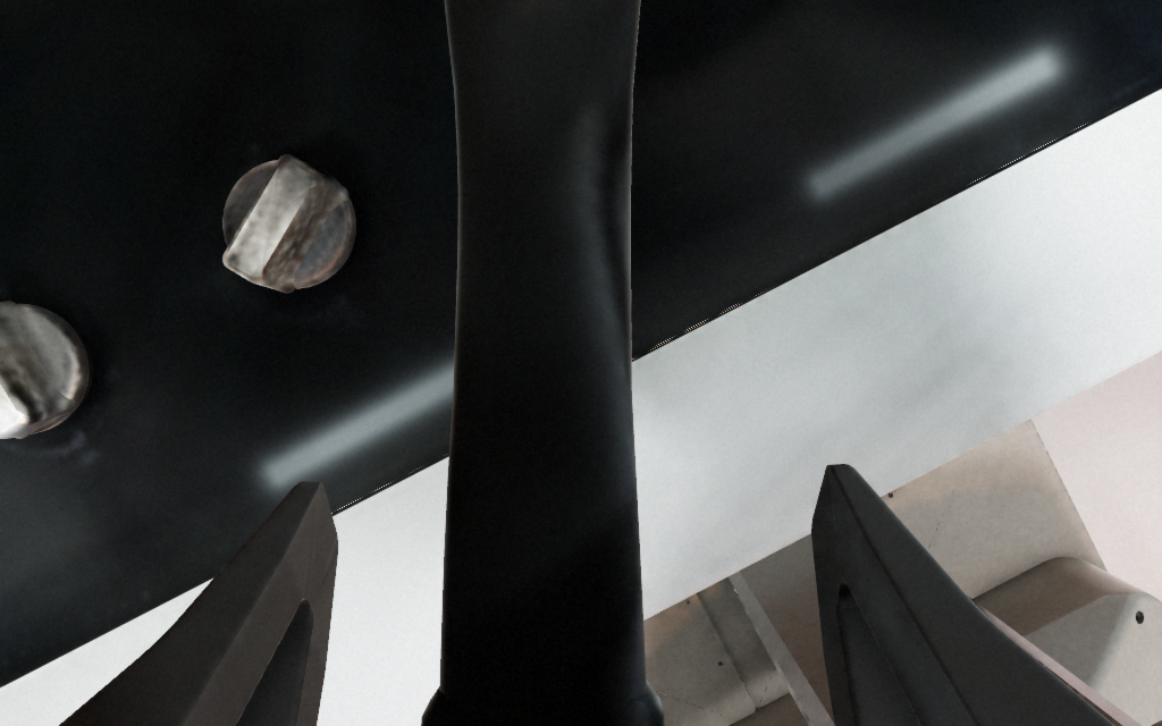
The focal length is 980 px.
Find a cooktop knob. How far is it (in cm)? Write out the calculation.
Position in the image: (306, 217)
Edges: (228, 196), (348, 256)
Size in pixels = √((348 - 228)² + (256 - 196)²) = 134 px
Actual size ≈ 3.9 cm
Depth = focal length · actual size / size in pixels = 980 · 3.9 / 134 = 28.5 cm
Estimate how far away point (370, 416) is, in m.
0.313
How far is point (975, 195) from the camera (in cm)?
32.3
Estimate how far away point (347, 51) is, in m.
0.306
